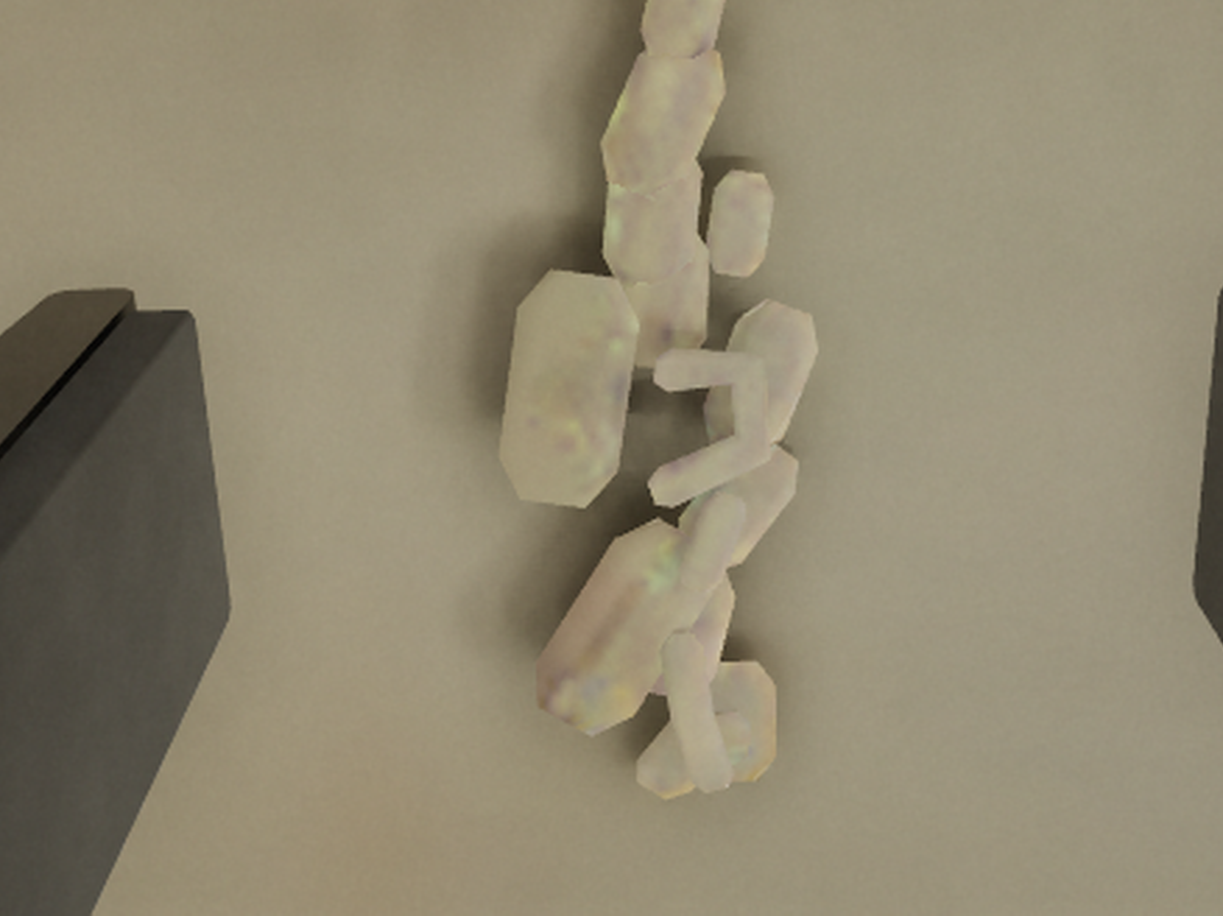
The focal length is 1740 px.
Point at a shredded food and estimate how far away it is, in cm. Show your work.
Pixel: (557, 397)
Opposite edges: (516, 313), (817, 345)
Size in the image = sqrt((817 - 516)**2 + (345 - 313)**2) = 303 px
Actual size ~ 2.3 cm
Depth = focal length * actual size / size in the image = 1740 * 2.3 / 303 = 13.2 cm
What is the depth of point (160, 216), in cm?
12.7
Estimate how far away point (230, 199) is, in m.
0.127
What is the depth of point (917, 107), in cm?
12.5
